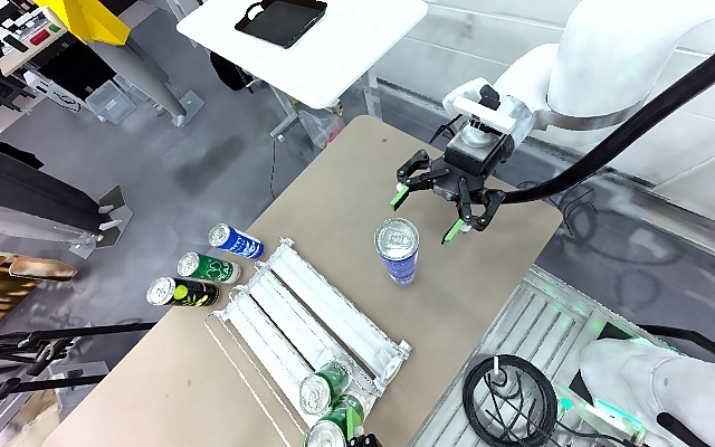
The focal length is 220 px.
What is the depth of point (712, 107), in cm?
88.5
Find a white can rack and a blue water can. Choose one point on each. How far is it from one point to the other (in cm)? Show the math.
White can rack: pixel (275, 295), depth ≈ 53.5 cm
Blue water can: pixel (390, 238), depth ≈ 26.4 cm
Difference in the image plane ≈ 28.0 cm
Depth difference = 53.5 - 26.4 = 27.1 cm
Total distance = sqrt(difference in the image plane^2 + depth difference^2) = sqrt(28.0^2 + 27.1^2) = 39.0 cm
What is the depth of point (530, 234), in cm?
47.3
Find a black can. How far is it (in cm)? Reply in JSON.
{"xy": [193, 291], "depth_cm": 50.4}
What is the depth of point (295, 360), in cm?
47.3
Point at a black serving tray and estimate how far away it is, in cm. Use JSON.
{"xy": [293, 17], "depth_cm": 100.3}
